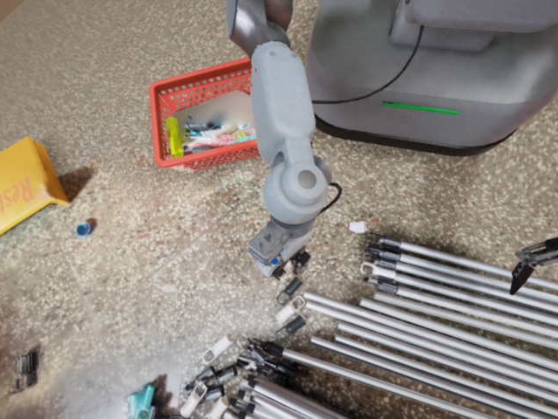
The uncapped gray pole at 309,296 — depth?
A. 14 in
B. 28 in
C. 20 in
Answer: B. 28 in
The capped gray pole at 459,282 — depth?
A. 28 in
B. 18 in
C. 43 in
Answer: A. 28 in
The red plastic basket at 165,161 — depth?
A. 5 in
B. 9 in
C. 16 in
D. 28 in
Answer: D. 28 in
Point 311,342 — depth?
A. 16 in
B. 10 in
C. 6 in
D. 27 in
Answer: D. 27 in
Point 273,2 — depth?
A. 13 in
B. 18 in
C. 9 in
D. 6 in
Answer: B. 18 in
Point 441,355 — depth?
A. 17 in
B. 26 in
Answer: B. 26 in
